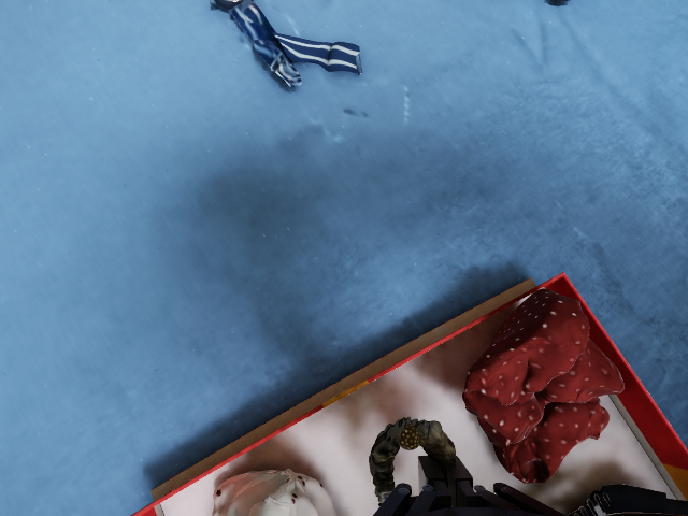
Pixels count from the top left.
Estimate the distance that separates the watch seen at column 338, row 55 and the spot at column 148, row 183. No need to be exact.
around 17 cm
Find the distance between the mottled hair tie seen at column 406, row 429 and the red polka dot scrunchie seen at column 524, row 396. No need to be exact.
around 6 cm
Need depth of the red polka dot scrunchie seen at column 524, row 396 from the camera. No need to be exact.
around 18 cm
Which is the more faraway one, the mottled hair tie seen at column 406, row 429 or the watch seen at column 338, row 55?
the watch
Need depth of the spot at column 350, row 474 from the camera. No need to be exact.
around 22 cm
